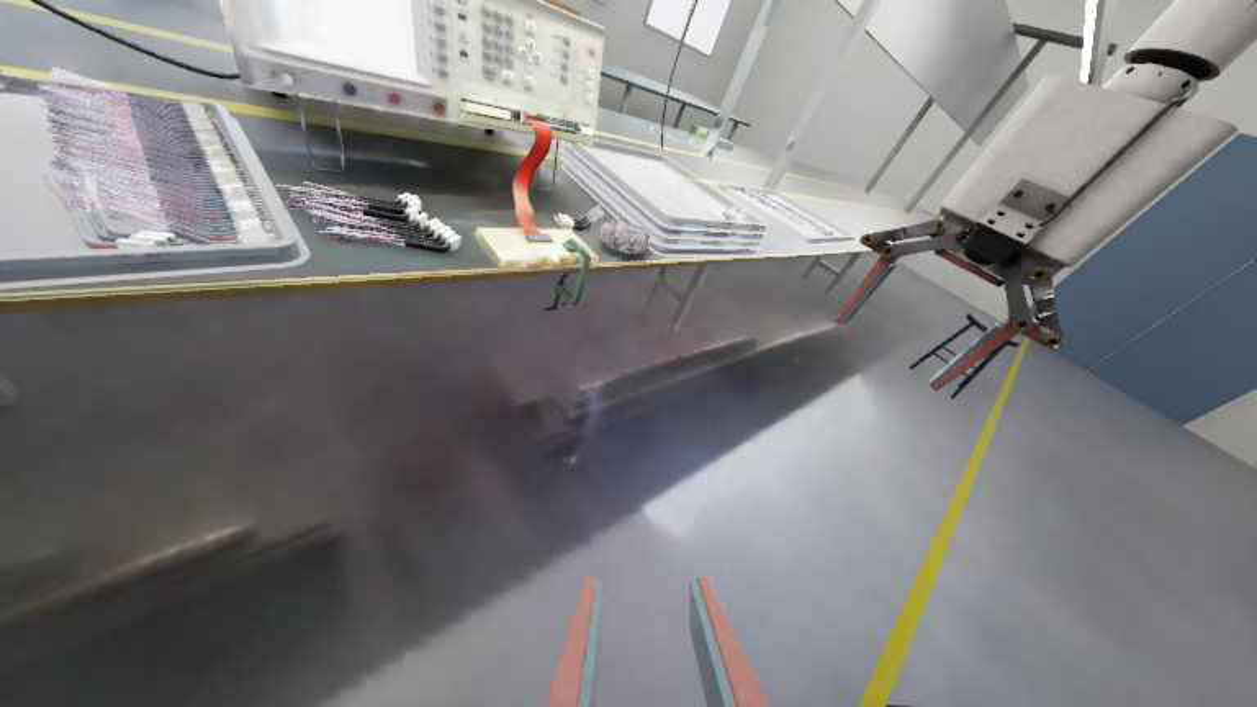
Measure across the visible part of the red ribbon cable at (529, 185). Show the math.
Physical size ≈ 14.8 cm
Opposite edges: (524, 233), (536, 121)
Size in pixels = √((536 − 524)² + (233 − 121)²) = 113 px
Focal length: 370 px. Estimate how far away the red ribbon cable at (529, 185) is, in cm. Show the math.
Distance from the camera = focal length × physical size / size in pixels = 370 × 14.8 / 113 = 48.5 cm
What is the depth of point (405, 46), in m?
0.422
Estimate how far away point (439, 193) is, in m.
0.528
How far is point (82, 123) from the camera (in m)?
0.375
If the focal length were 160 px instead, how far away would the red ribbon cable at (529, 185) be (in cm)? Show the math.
Distance from the camera = focal length × physical size / size in pixels = 160 × 14.8 / 113 = 21.0 cm
